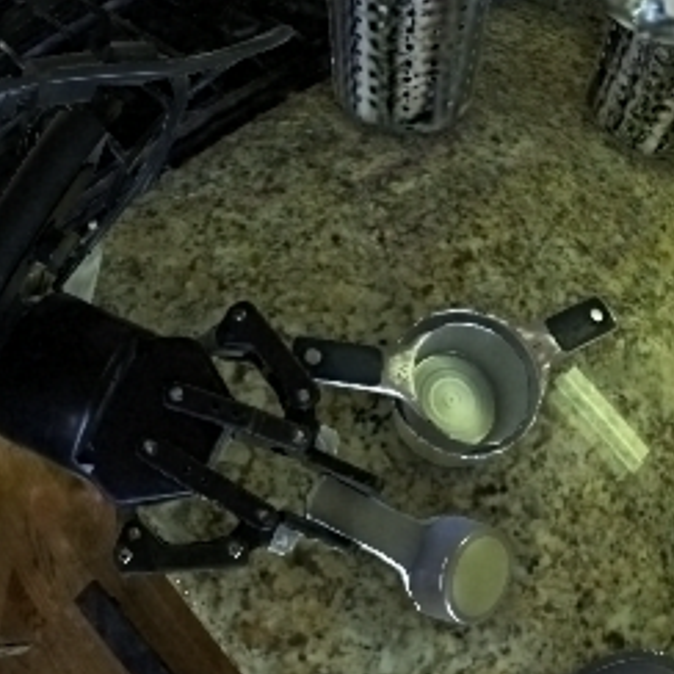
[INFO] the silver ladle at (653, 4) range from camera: 227 millimeters
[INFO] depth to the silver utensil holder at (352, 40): 376 millimeters
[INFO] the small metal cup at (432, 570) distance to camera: 258 millimeters
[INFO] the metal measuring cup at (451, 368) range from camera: 345 millimeters
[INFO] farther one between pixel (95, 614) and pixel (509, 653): pixel (95, 614)
